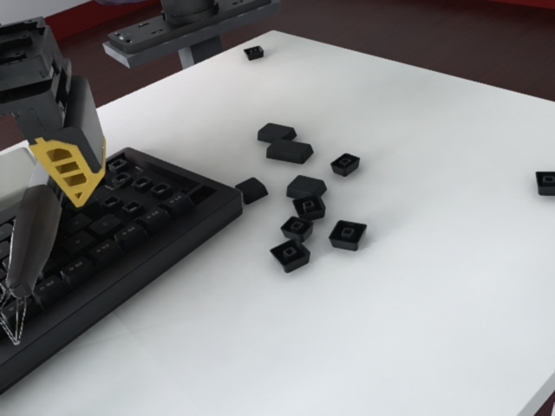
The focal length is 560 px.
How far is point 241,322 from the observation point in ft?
0.94

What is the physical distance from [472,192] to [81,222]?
240 mm

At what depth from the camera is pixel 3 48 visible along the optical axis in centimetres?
26.4

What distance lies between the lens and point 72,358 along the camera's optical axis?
287mm

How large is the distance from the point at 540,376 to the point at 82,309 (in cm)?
22.1

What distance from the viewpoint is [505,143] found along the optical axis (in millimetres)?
379

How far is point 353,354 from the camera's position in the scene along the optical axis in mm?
261

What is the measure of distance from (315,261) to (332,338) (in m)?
0.06

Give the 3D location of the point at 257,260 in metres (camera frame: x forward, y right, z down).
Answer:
(0.324, -0.011, 0.030)

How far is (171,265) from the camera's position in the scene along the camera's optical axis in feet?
1.08

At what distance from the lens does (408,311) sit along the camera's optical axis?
276mm

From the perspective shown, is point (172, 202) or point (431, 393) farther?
point (172, 202)

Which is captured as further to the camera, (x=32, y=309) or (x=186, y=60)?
(x=186, y=60)

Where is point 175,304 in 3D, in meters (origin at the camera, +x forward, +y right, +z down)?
(0.306, -0.056, 0.053)

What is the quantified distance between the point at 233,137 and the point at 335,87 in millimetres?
108

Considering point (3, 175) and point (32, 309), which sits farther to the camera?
point (3, 175)

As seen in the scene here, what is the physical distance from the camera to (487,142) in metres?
0.38
